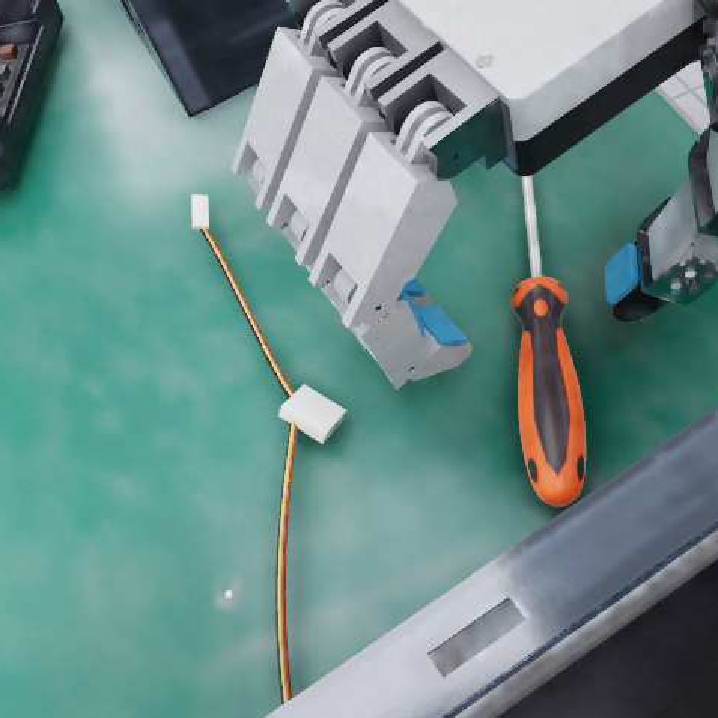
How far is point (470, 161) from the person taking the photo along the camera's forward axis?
0.794ft

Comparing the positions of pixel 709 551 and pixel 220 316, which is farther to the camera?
pixel 220 316

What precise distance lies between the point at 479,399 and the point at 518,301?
4.9cm

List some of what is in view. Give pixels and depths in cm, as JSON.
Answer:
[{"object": "loose cable", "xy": [307, 411], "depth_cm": 36.0}]

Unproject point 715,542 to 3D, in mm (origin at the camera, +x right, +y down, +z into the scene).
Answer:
(121, 62, 267)

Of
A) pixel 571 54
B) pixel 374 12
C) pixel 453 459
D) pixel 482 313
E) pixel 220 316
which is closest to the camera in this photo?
pixel 571 54

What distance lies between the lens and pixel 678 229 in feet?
0.964

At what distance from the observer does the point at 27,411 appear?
0.418 metres

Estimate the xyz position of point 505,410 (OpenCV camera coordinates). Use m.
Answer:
(0.067, 0.023, 0.361)

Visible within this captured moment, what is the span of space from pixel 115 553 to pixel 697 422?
28.9 centimetres

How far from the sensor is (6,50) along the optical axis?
0.555 meters

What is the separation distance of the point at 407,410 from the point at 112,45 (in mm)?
381

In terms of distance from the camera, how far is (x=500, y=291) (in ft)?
1.294

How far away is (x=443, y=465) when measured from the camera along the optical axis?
35.3 cm

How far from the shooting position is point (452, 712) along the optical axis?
137 mm

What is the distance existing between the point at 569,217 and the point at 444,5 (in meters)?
0.188

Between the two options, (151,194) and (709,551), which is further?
(151,194)

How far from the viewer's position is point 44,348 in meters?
0.438
